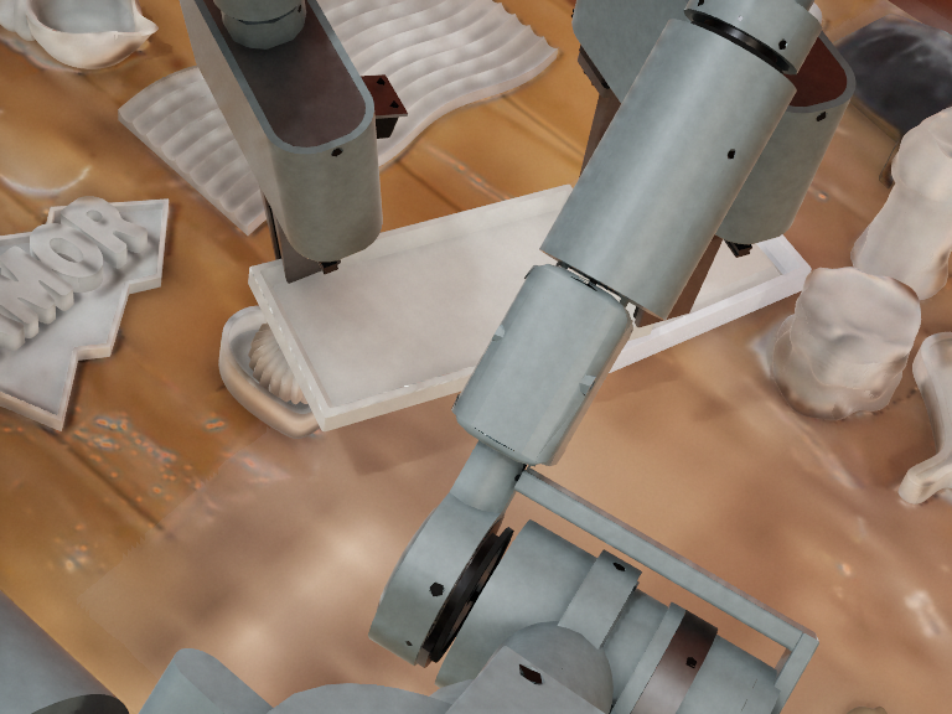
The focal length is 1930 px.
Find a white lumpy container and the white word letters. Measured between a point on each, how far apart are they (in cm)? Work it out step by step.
White lumpy container: pixel (858, 312), depth ≈ 106.6 cm
White word letters: pixel (45, 283), depth ≈ 103.7 cm
Offset in the image plane ≈ 44.4 cm
Depth offset = 106.6 − 103.7 = 2.9 cm
Straight-line distance = √(offset in the image plane² + depth offset²) = √(44.4² + 2.9²) = 44.5 cm
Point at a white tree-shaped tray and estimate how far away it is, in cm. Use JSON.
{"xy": [50, 371], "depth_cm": 101.9}
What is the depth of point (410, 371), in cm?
97.1
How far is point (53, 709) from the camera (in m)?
0.332
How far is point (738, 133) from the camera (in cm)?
67.8
